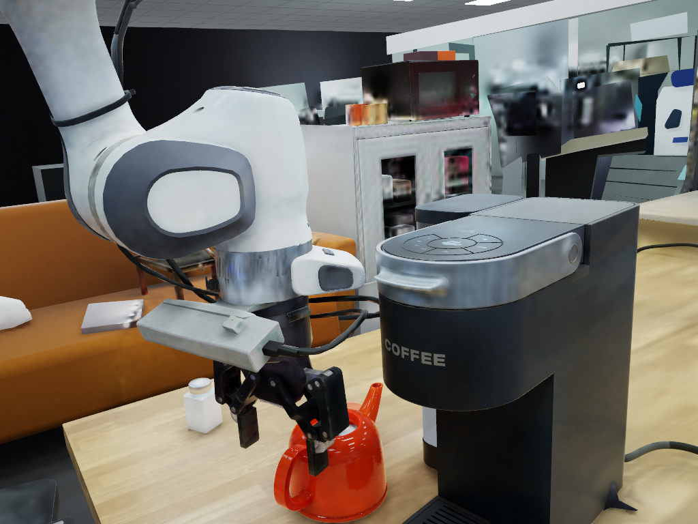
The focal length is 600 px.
what is distance of the flat silver slab at column 98, row 314 to the camera
Use cm. about 223.3 cm
I need to know: is the black coffee machine at column 523, row 331 over 60 cm from the camera? Answer yes or no. no
Camera distance of the white container at column 209, row 411? Use cm. about 80.3 cm
